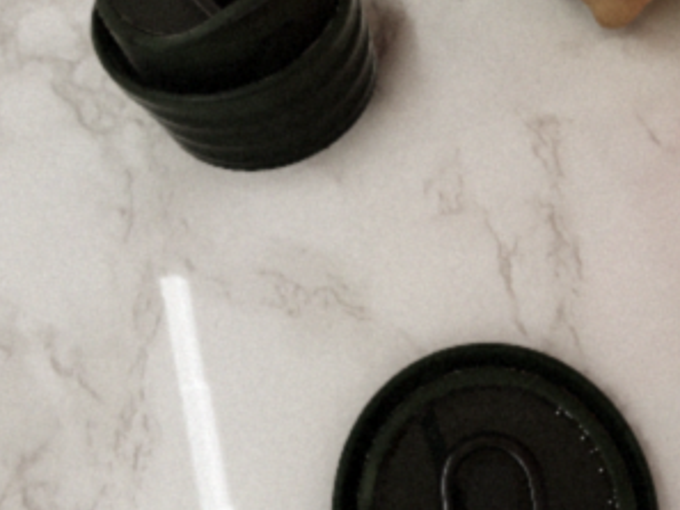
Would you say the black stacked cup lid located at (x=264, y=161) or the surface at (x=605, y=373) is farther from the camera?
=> black stacked cup lid located at (x=264, y=161)
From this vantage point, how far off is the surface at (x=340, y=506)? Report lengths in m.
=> 0.142
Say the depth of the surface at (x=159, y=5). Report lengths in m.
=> 0.172
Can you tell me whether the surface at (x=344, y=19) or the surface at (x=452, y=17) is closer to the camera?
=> surface at (x=344, y=19)
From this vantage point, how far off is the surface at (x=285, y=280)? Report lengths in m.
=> 0.183
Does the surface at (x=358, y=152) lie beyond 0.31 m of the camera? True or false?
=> false
